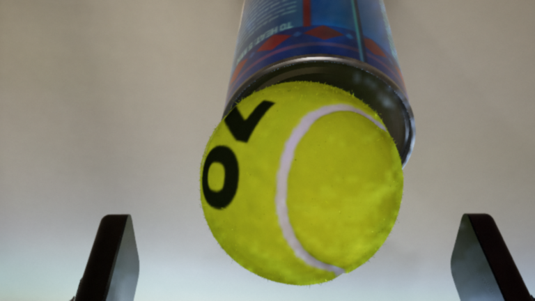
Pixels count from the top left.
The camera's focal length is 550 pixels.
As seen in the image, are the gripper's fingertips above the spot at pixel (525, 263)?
Yes
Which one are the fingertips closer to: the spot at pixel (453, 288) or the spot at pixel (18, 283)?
The spot at pixel (453, 288)
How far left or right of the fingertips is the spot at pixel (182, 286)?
Left by 7.8cm
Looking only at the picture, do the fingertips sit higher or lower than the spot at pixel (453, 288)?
Higher
